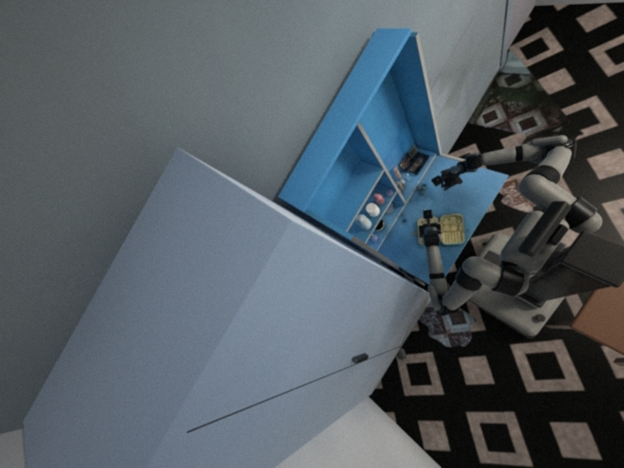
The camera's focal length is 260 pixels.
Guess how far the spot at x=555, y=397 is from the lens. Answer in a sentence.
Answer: From where the picture was taken, the spot at x=555, y=397 is about 60.0 inches away.
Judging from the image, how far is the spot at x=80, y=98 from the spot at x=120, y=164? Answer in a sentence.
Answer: The straight-line distance between the spot at x=80, y=98 and the spot at x=120, y=164 is 5.9 inches.
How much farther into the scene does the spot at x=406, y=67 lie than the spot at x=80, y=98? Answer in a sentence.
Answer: Behind the spot at x=80, y=98, at a greater camera distance, sits the spot at x=406, y=67, by 20.0 inches.
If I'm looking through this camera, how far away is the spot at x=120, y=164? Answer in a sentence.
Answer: The spot at x=120, y=164 has a depth from the camera of 25.1 inches.
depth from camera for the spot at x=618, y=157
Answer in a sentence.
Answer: From where the picture was taken, the spot at x=618, y=157 is about 65.2 inches away.
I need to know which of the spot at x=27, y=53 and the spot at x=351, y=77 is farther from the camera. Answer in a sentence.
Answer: As for the spot at x=27, y=53 and the spot at x=351, y=77, the farther away is the spot at x=351, y=77.
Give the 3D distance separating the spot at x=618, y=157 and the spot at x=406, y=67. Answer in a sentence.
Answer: The distance separating the spot at x=618, y=157 and the spot at x=406, y=67 is roughly 66.2 inches.
